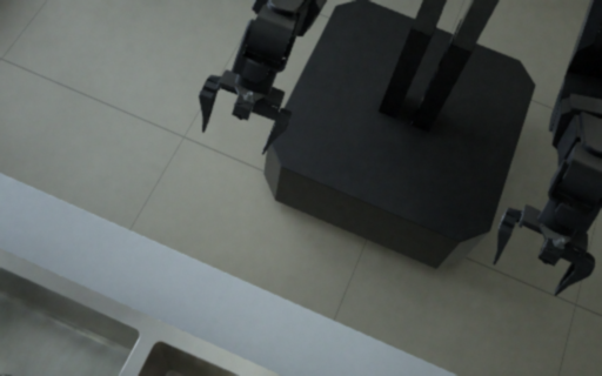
- Quick one: depth of the spot at pixel column 158, row 112, in feet?
= 6.7
- How long would a straight line from the spot at pixel column 393, row 170 to the spot at pixel column 521, row 331 be, in feet?
= 1.9
- Which sits closer to the camera, the spot at pixel column 333, row 315 or the spot at pixel column 509, row 0, in this frame?
= spot at pixel column 333, row 315
- how far apart the spot at pixel column 509, row 0 and the spot at pixel column 128, row 161
Use feet.
= 4.6
- Is the spot at pixel column 521, row 331 nearer than 10 ft to the camera or not?
= Yes
- camera to the spot at pixel column 393, row 170 distance pls
Use feet.
= 5.8
- How far apart are the spot at pixel column 132, row 176 and the spot at pixel column 158, row 112 in real space, point to point, in feet?
= 0.7
